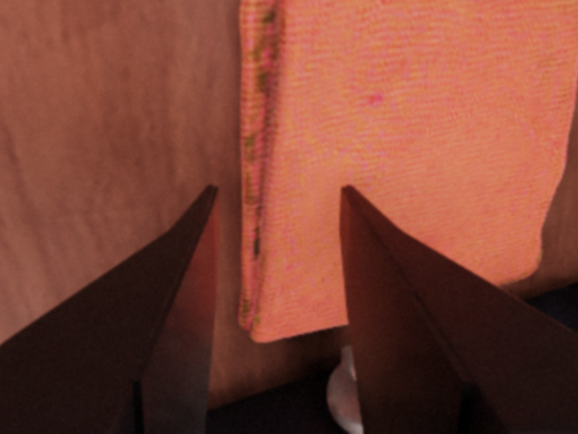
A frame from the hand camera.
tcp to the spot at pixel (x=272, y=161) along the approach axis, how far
10 mm
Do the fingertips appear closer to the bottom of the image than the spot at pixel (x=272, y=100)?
yes
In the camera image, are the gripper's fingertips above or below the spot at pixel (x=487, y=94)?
below
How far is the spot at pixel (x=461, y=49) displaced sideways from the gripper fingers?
48 mm to the right
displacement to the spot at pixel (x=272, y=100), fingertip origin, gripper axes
2 mm to the left; 25 mm up; 12 mm forward
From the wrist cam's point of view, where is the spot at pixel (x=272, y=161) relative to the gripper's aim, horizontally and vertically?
2 mm to the left; 9 mm up
